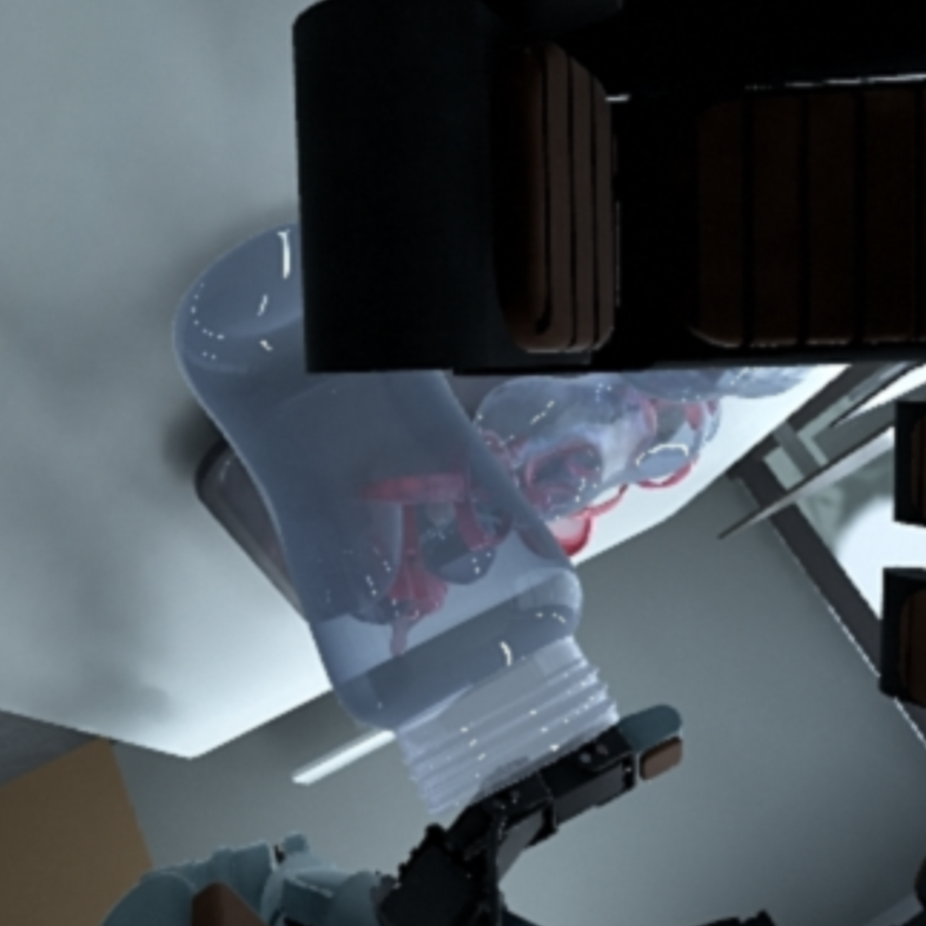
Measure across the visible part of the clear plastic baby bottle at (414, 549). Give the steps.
Physical size ≈ 13.9 cm
Edge pixels: (257, 235), (527, 775)
Size in pixels = sqrt((527 - 257)^2 + (775 - 235)^2) = 604 px
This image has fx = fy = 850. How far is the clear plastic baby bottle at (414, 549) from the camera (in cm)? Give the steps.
Depth = focal length * physical size / size in pixels = 850 * 13.9 / 604 = 19.6 cm
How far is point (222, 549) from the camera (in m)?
0.439
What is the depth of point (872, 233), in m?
0.060
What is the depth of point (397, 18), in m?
0.043
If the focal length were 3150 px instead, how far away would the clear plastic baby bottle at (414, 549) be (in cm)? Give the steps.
Depth = focal length * physical size / size in pixels = 3150 * 13.9 / 604 = 72.5 cm
